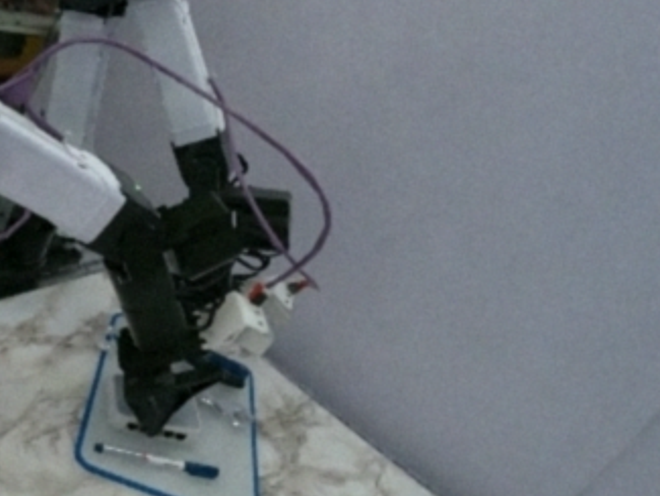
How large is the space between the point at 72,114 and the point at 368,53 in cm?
43.1

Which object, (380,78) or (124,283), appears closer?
(124,283)

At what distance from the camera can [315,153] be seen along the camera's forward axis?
97.2 centimetres

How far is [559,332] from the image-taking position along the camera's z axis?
34.86 inches

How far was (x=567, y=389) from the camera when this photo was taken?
88.8 centimetres

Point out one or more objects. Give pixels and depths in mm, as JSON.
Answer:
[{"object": "whiteboard", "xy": [242, 460], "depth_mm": 739}]

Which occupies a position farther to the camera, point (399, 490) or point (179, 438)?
point (399, 490)

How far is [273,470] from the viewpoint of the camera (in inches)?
29.95

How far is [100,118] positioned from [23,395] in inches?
23.43

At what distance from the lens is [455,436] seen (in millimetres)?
947

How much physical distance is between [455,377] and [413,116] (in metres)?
0.376

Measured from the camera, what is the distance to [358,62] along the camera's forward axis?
93.8 centimetres

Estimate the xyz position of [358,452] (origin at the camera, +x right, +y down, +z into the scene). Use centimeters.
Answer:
(4.3, 28.4, 89.8)

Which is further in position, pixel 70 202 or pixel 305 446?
pixel 305 446

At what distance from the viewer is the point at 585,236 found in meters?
0.862

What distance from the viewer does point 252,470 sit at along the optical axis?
28.85 inches

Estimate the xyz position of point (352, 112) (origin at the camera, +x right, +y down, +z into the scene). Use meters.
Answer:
(0.034, -0.195, 0.949)

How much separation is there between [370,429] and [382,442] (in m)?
0.027
